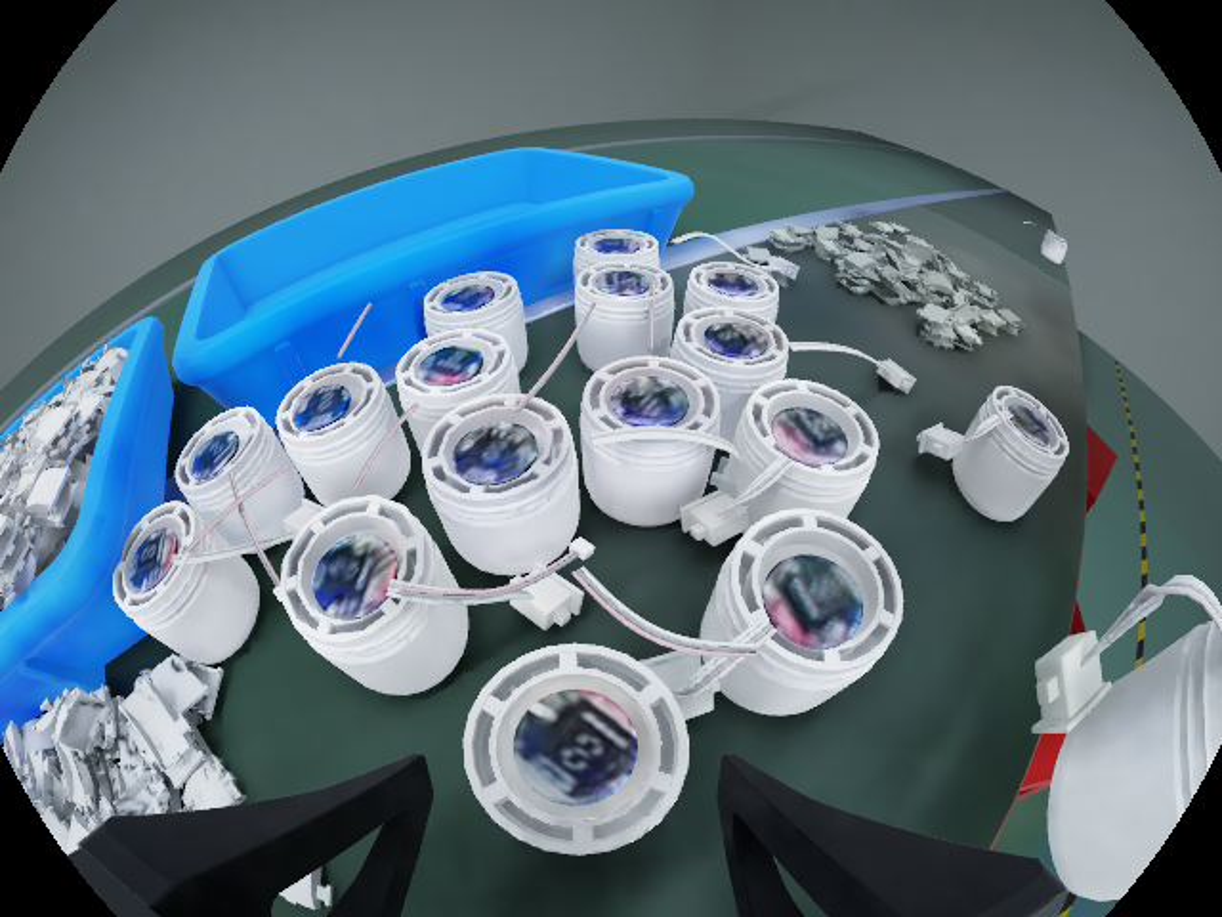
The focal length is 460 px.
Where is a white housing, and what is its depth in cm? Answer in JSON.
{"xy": [482, 455], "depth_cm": 14.8}
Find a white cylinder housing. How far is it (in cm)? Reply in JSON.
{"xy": [566, 707], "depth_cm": 9.7}
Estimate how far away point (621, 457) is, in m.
0.159
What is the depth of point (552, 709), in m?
0.097
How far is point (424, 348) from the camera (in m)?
0.193
